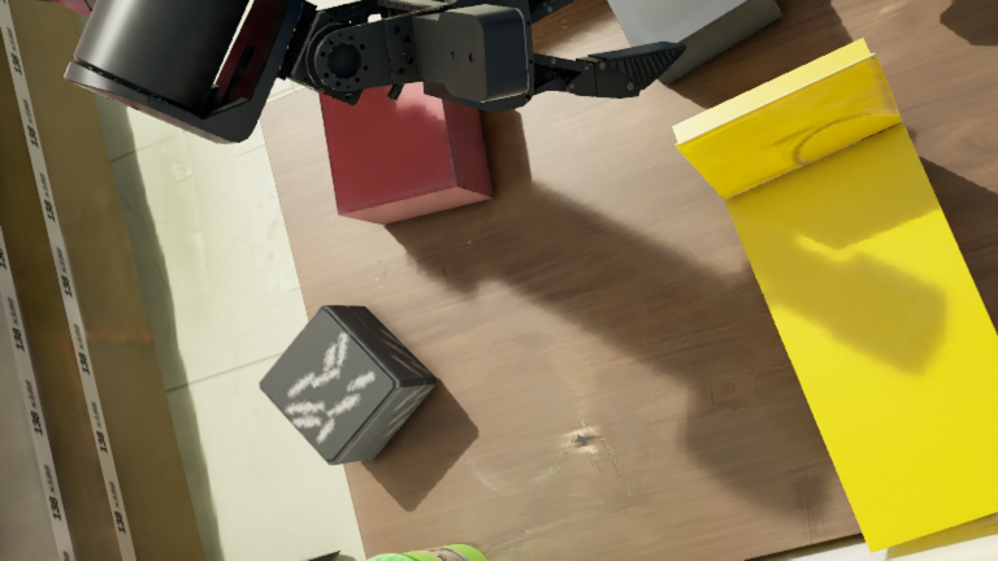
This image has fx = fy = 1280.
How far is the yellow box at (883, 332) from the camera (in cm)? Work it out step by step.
True size ~ 32.8 cm
Endpoints: (766, 82), (971, 520)
Apparent size = sqrt((971 - 766)**2 + (520 - 82)**2) = 484 px
Depth = focal length * true size / apparent size = 1280 * 32.8 / 484 = 86.7 cm
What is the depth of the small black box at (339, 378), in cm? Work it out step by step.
True size ~ 12.4 cm
Endpoints: (296, 335), (394, 433)
Apparent size = sqrt((394 - 296)**2 + (433 - 335)**2) = 139 px
Depth = focal length * true size / apparent size = 1280 * 12.4 / 139 = 114.2 cm
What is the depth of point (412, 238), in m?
1.147
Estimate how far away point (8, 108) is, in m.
1.936
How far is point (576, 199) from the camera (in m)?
1.095
